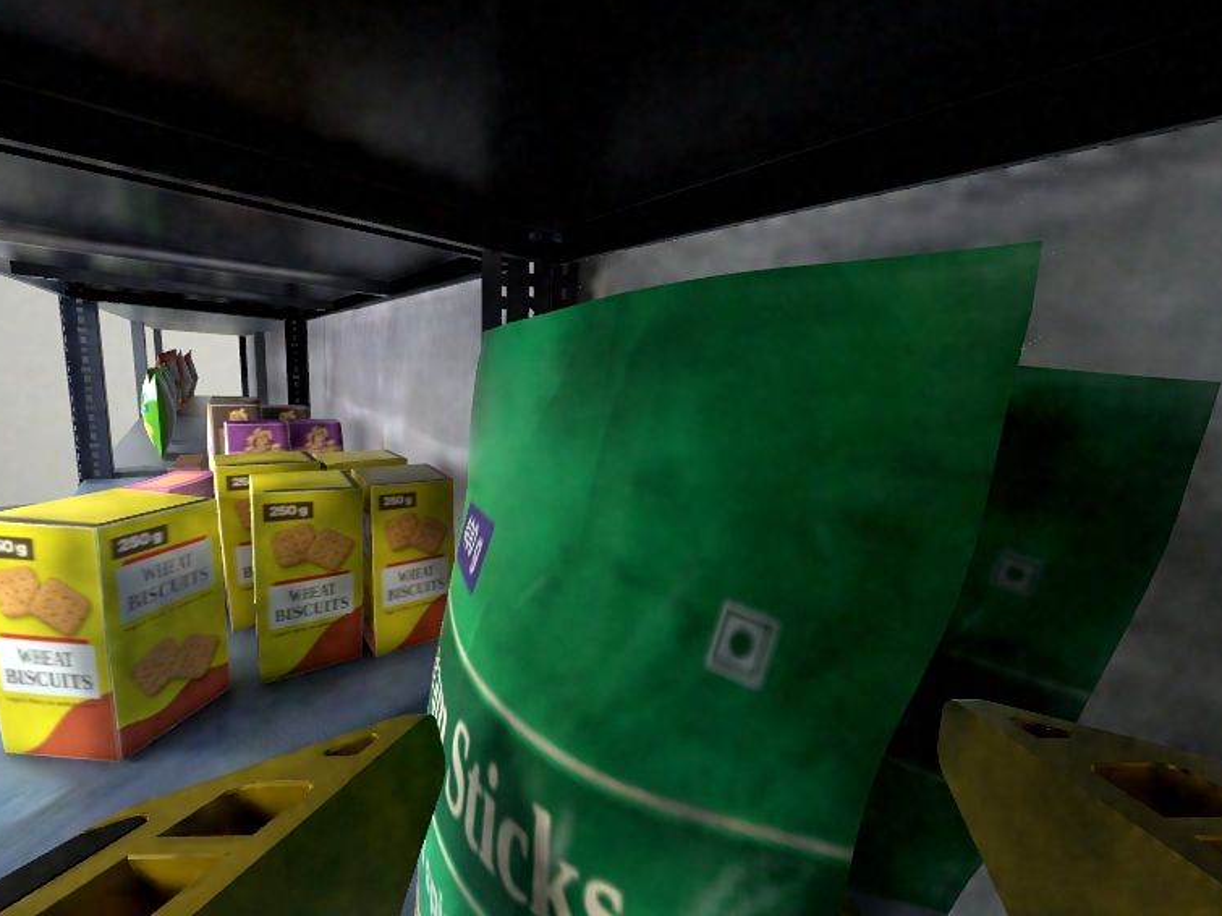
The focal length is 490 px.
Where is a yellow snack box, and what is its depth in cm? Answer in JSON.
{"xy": [107, 631], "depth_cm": 31.5}
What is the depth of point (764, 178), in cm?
22.7
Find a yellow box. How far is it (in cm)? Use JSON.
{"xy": [308, 623], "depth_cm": 42.9}
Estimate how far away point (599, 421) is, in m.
0.103
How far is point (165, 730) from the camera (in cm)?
35.7
